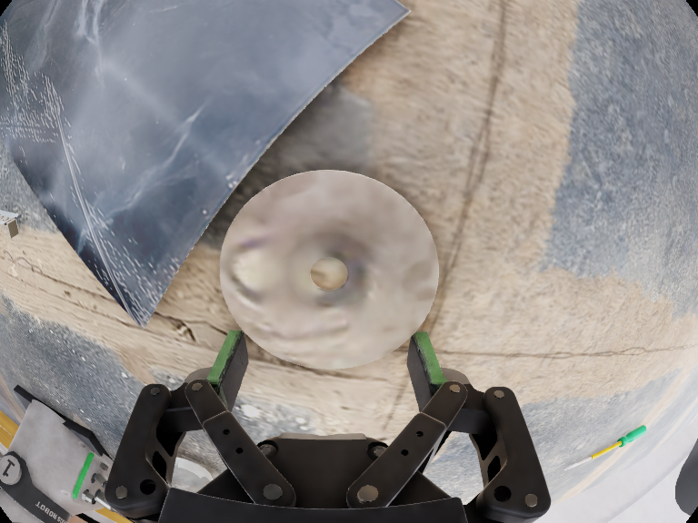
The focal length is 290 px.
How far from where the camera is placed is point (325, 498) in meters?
0.07

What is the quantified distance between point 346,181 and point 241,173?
42 millimetres

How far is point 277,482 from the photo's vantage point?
6.5 cm

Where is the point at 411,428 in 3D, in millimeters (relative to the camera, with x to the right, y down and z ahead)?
(20, 55, 85)

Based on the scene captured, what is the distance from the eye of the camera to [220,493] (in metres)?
0.06

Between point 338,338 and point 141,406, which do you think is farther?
point 338,338

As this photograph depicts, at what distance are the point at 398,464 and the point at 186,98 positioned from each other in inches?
6.08

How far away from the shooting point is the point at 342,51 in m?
0.09

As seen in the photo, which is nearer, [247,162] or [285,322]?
[247,162]

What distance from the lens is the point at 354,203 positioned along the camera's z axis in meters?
0.12

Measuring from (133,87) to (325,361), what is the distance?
0.550ft

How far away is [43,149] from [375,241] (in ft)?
0.68

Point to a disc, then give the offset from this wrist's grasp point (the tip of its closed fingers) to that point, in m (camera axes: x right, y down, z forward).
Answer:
[327,328], offset (0.001, -0.007, -0.017)

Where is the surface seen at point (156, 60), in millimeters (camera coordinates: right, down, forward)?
(-86, -90, 90)

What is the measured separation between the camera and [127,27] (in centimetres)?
8.1

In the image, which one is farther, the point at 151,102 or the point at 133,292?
the point at 133,292

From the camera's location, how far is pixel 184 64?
9.1 centimetres

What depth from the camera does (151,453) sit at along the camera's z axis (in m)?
0.07
